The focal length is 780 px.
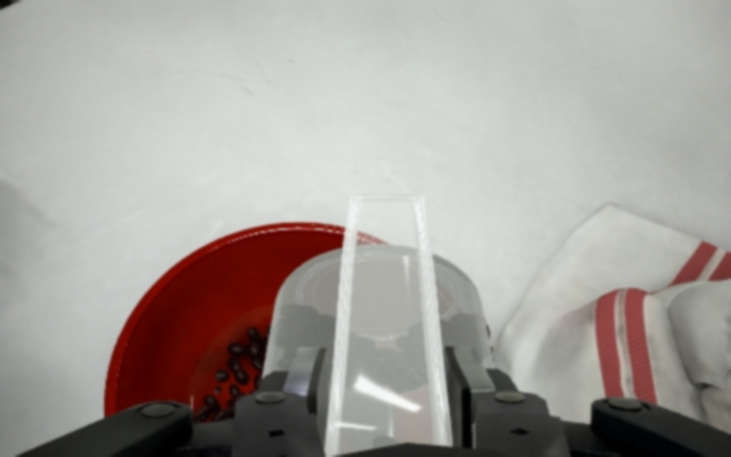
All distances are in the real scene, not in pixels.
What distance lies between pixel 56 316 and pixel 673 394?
0.31 metres

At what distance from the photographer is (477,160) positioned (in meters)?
0.48

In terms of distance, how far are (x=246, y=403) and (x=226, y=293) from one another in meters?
0.26

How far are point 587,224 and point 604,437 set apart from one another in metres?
0.34

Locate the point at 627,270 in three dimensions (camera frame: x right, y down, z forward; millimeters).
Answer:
(148, 24, 442)

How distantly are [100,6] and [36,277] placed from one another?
0.703 feet

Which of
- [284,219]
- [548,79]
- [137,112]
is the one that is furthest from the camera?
[548,79]

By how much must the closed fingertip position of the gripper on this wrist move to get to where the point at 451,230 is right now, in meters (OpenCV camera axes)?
(0.046, -0.036, 0.272)

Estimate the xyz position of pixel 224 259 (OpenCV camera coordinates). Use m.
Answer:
(-0.068, 0.015, 0.375)

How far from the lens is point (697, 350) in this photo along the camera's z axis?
375 mm

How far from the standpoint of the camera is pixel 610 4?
1.893ft

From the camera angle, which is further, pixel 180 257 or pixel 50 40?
pixel 50 40

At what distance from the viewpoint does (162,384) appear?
364mm

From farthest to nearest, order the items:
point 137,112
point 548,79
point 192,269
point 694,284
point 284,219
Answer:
point 548,79 > point 137,112 > point 284,219 > point 694,284 > point 192,269

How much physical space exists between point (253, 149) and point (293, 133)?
0.03 metres

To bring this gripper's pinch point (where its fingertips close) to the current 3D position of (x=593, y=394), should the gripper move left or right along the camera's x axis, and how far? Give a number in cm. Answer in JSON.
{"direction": "right", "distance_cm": 10.7}

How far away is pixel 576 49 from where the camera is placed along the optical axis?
0.55 meters

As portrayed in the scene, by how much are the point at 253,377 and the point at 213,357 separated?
2.2 centimetres

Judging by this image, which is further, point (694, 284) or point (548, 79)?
point (548, 79)

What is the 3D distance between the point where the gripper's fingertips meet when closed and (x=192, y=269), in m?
0.20

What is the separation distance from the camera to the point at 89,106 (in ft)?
1.59

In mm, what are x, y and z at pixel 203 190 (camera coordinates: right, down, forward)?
(-95, -22, 457)

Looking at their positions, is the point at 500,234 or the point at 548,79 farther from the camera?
the point at 548,79

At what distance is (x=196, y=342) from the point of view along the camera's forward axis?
15.06 inches

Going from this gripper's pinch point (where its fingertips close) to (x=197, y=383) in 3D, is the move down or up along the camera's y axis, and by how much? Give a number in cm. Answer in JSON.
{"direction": "down", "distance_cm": 3.9}

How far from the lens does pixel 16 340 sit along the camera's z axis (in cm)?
39.7

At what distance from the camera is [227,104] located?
1.623 ft
